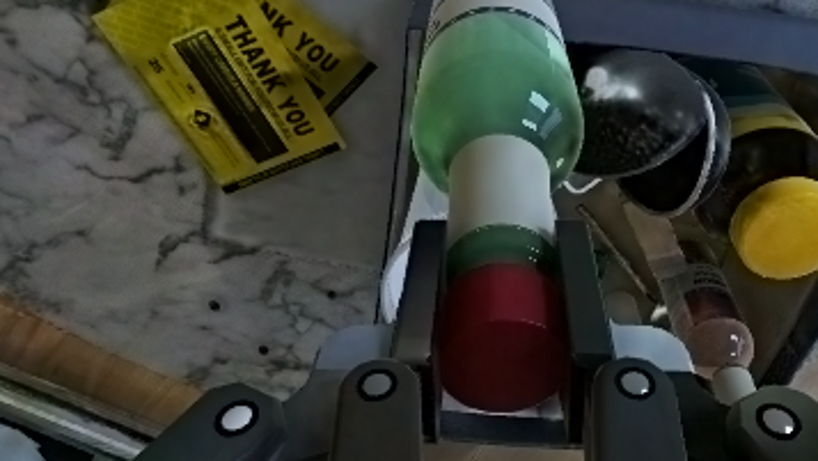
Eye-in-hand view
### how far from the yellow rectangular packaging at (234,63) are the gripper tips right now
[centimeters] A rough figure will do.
About 37cm.

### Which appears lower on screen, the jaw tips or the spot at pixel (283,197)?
The jaw tips.

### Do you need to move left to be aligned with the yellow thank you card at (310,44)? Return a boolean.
true

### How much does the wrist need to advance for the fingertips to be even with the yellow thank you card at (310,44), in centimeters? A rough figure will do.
Approx. 32cm.

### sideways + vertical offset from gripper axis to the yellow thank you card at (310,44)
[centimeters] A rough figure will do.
Left 12cm, down 8cm.

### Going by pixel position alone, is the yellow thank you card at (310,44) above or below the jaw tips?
Above.

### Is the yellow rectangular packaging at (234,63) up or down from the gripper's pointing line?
Down.

